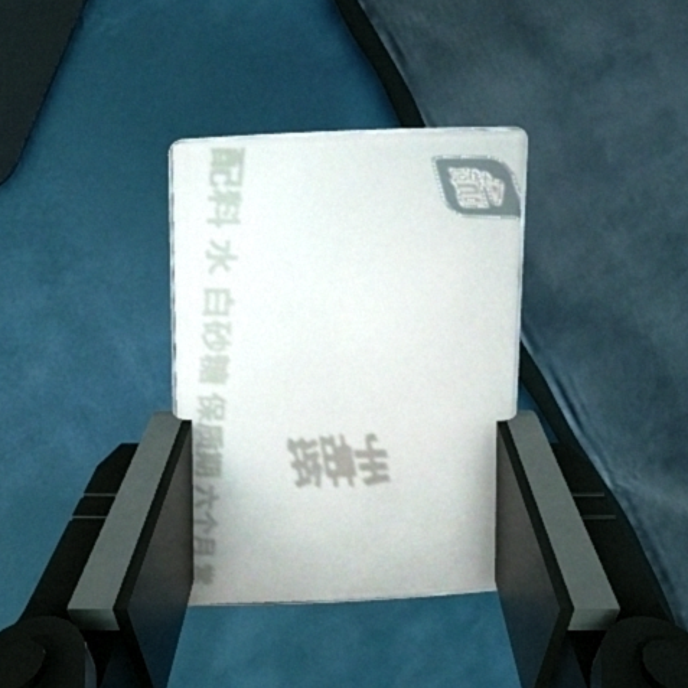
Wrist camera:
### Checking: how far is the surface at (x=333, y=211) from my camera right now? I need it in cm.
8.8 cm

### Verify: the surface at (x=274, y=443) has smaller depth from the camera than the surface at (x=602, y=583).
no

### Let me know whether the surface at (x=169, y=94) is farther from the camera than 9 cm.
yes

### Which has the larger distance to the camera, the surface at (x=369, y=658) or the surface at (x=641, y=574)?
the surface at (x=369, y=658)

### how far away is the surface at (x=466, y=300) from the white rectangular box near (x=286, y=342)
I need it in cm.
2.8 cm

